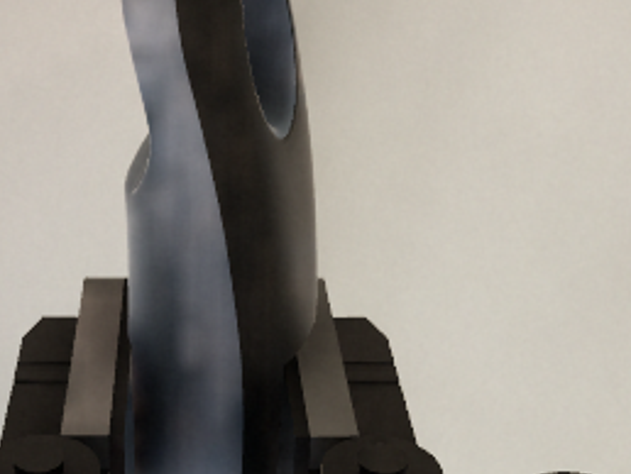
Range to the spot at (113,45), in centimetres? ~28.2 centimetres
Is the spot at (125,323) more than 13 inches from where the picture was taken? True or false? false
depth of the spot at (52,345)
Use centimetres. ~17.7 centimetres
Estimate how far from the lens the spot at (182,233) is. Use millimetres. ~152 millimetres
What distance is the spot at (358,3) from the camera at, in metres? ~0.356 metres
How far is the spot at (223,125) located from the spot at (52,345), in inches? ~1.9 inches
